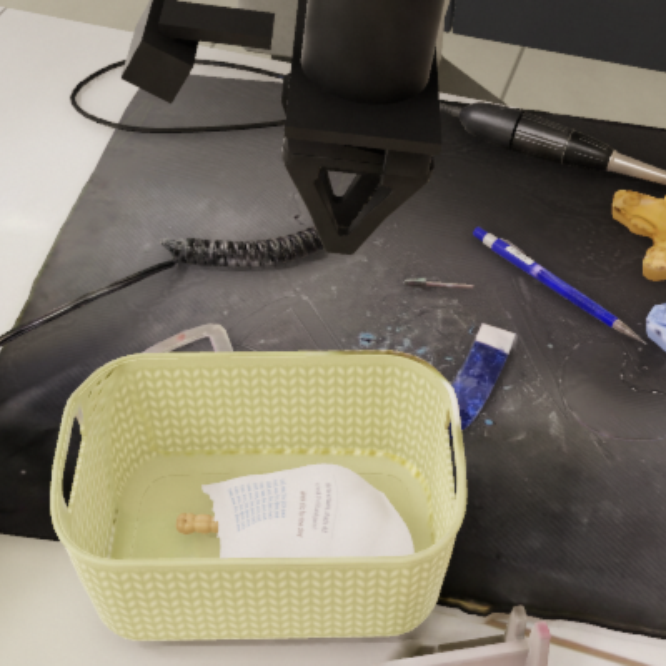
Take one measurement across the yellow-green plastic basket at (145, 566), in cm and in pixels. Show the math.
True size ~ 18.2 cm
Edge pixels: (50, 498), (465, 491)
Size in the image = sqrt((465 - 50)**2 + (498 - 491)**2) = 415 px
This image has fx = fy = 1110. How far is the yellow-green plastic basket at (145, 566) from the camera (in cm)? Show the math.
Depth = focal length * true size / size in the image = 1110 * 18.2 / 415 = 48.7 cm
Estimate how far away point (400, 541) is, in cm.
51.5
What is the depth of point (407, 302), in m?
0.67
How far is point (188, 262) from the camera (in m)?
0.68
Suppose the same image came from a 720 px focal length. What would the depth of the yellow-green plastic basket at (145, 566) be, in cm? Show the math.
Depth = focal length * true size / size in the image = 720 * 18.2 / 415 = 31.6 cm
